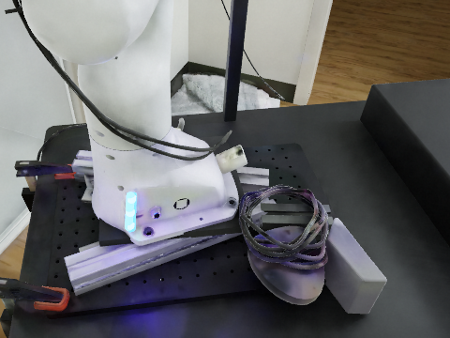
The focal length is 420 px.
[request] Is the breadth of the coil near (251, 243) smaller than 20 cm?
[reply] yes
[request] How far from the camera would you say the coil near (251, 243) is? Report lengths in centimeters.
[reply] Roughly 57.1 cm from the viewpoint.
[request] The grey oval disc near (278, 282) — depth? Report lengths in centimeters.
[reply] About 54.7 cm.
